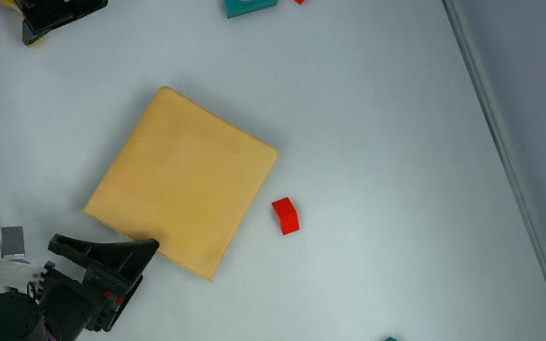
what is distance of the teal block located at 233,4 to the camera
Give it in cm. Digits only.
Answer: 83.8
Camera-to-red block located at 285,217 range, in cm? Digits only.
Answer: 81.4
The tan box located at 183,176 — depth, in cm? Digits only.
Answer: 76.1
How far is pixel 26,3 from where the picture was taken, in cm? Digits only.
Answer: 69.4
